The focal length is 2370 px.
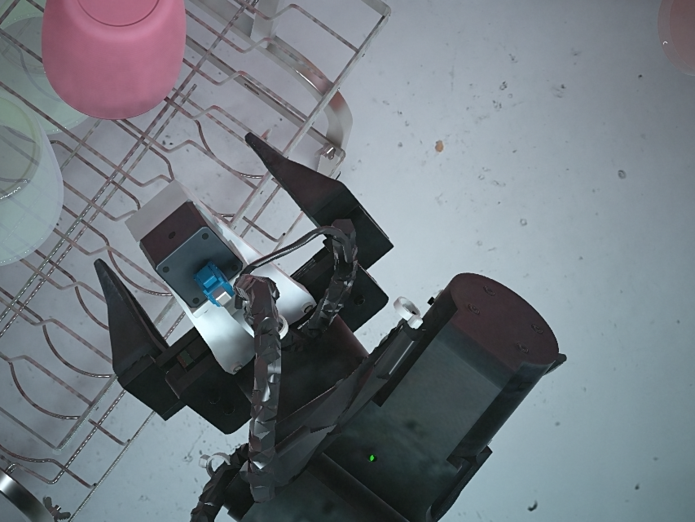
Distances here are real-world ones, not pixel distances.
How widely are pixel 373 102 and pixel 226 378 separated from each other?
53.2cm

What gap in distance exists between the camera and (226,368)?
3.512ft

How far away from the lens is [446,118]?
5.235 feet

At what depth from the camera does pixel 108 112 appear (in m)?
1.262

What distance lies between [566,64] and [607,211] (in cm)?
10.7

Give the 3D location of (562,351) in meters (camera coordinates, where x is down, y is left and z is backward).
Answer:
(0.060, -0.142, -1.564)

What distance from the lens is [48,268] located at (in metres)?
1.536

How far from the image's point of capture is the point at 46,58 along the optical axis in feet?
4.102

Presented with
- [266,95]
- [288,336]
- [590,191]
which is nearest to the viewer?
[288,336]

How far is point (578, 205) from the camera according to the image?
1591mm

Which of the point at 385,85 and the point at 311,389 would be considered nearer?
the point at 311,389

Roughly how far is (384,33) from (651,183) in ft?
0.681

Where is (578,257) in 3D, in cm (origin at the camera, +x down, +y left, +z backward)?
(-0.2, -15.5, -158.2)

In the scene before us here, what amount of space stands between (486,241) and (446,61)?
12.8 centimetres

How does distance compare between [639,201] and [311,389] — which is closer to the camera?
[311,389]

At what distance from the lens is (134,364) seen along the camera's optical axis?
42.90 inches

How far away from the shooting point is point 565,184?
5.230 ft
